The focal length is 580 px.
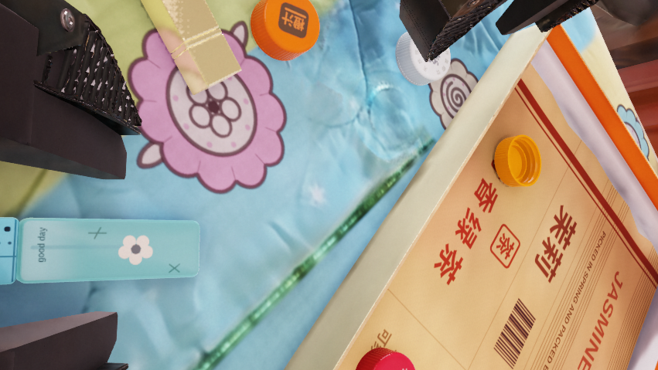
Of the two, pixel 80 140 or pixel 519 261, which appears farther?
pixel 519 261

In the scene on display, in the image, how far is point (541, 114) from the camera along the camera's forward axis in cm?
37.7

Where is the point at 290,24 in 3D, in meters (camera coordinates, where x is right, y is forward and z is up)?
(-0.018, 0.264, 0.073)

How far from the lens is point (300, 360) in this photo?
0.850ft

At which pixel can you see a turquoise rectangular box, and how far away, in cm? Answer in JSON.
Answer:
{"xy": [169, 246], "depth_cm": 22.7}

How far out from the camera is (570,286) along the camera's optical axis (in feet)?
1.24

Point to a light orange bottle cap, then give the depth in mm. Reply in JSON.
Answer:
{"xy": [509, 157], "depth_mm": 353}

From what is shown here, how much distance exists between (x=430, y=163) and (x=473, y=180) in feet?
0.12

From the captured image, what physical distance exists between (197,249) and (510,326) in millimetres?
202

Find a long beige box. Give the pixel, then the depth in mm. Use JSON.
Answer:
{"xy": [206, 54], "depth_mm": 235}

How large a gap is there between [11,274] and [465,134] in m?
0.22

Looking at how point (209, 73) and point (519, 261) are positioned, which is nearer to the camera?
point (209, 73)

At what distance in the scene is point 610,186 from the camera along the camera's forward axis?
0.41 meters

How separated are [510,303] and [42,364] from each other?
27.3cm

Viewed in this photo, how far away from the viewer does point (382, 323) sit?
291 millimetres

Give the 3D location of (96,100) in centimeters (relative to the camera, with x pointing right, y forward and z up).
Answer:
(-6.2, 15.5, 2.3)

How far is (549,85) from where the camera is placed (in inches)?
15.08

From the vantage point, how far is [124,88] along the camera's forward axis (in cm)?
17.3

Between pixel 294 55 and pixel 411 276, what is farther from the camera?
pixel 411 276

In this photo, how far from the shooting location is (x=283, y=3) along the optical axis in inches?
10.35
